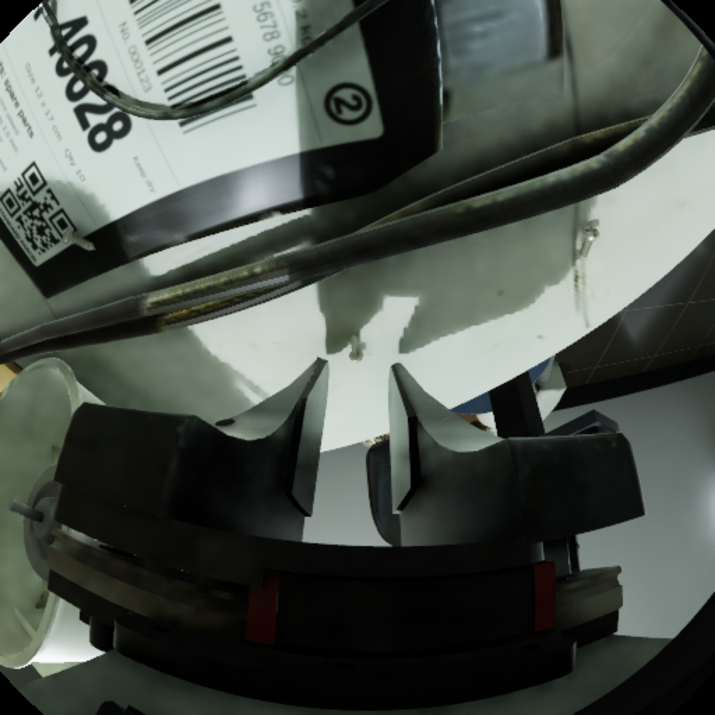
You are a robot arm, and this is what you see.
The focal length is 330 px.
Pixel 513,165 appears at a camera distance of 7 centimeters.
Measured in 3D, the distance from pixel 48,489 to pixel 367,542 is 170 centimeters.
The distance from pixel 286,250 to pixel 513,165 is 8 centimeters.
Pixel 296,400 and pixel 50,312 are 16 centimeters apart.
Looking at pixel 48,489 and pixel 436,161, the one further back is pixel 48,489.
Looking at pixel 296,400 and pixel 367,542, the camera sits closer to pixel 296,400.
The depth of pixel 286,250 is 11 centimeters.
